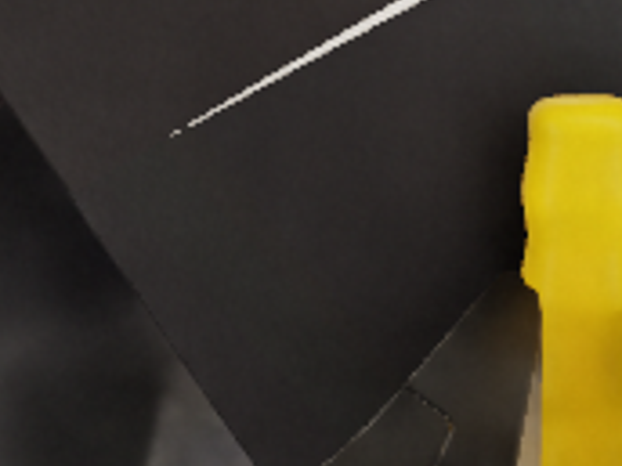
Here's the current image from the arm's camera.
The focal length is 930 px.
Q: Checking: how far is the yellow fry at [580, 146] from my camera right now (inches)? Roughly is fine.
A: 4 in.
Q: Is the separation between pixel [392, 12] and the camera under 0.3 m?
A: Yes.
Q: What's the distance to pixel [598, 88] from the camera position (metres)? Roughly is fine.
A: Maybe 0.11 m.
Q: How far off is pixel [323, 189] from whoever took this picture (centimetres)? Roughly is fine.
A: About 11 cm from the camera.
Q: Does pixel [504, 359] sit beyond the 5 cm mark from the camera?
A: Yes.
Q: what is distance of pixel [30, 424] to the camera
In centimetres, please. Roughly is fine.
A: 100 cm, roughly.
